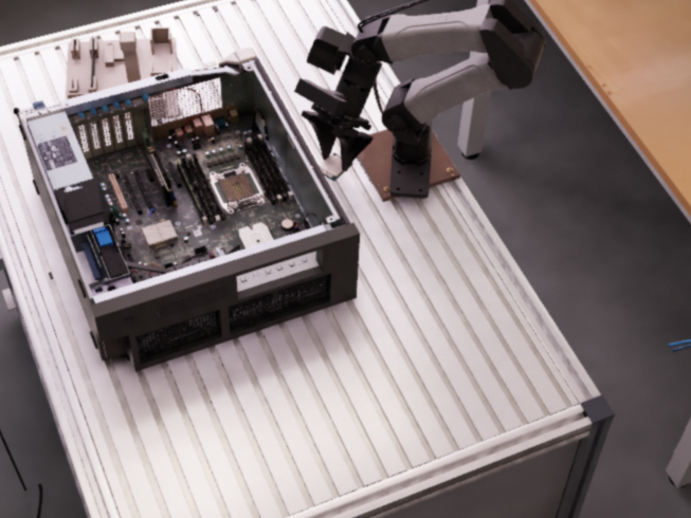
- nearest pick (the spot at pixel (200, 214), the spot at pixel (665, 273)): The spot at pixel (200, 214)
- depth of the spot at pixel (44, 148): 2.08m
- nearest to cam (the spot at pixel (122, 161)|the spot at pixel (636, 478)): The spot at pixel (122, 161)
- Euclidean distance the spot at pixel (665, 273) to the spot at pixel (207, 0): 1.37m
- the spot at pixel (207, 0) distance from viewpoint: 2.58m
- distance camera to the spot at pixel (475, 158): 3.41m
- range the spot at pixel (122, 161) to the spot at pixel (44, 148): 0.21m
